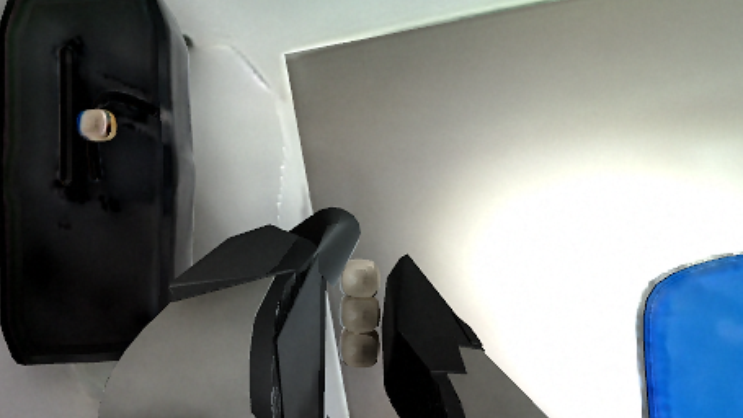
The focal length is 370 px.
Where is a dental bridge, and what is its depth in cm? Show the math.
Pixel: (356, 311)
Endpoints: (360, 259), (360, 366)
Size in the image = 366 − 259 = 107 px
True size ≈ 2.5 cm
Depth = focal length × true size ÷ size in the image = 370 × 2.5 ÷ 107 = 8.6 cm
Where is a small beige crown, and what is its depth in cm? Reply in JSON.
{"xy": [98, 124], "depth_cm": 10.3}
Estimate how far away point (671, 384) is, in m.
0.116
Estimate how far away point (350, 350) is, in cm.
8.7
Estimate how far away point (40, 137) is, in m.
0.111
